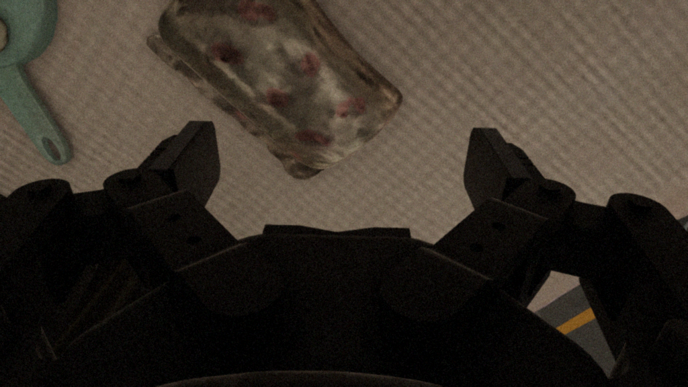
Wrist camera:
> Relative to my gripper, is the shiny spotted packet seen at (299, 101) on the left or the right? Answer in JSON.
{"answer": "left"}
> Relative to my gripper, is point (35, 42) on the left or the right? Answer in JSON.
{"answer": "left"}
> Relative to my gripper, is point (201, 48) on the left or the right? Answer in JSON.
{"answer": "left"}
